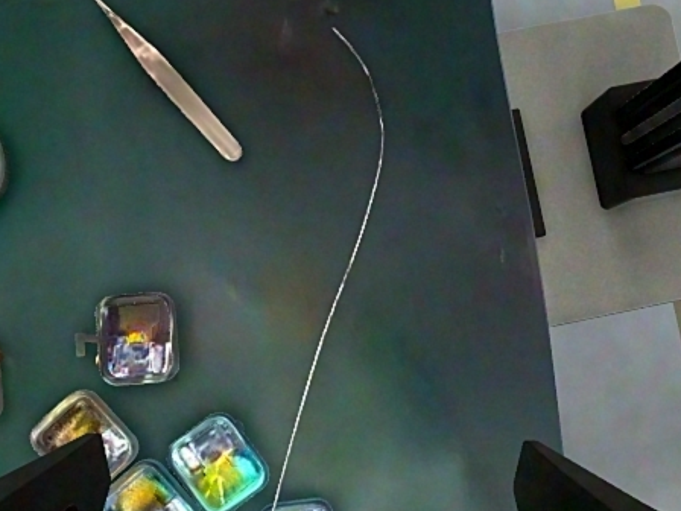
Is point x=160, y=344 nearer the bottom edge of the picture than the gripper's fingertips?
no
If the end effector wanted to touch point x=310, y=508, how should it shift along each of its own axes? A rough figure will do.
left 0.01 m, down 0.12 m, forward 0.10 m
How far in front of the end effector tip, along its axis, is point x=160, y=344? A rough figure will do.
0.13 m
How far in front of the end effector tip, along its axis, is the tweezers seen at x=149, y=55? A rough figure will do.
0.21 m
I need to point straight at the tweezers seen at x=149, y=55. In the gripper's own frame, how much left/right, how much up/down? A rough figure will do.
left 0.09 m, up 0.08 m
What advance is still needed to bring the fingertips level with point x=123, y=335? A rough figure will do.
0.14 m
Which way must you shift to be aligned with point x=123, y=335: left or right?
left
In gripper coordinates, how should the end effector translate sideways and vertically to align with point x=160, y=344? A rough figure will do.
left 0.08 m, down 0.05 m
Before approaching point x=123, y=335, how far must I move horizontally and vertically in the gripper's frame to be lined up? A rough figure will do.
left 0.10 m, down 0.05 m
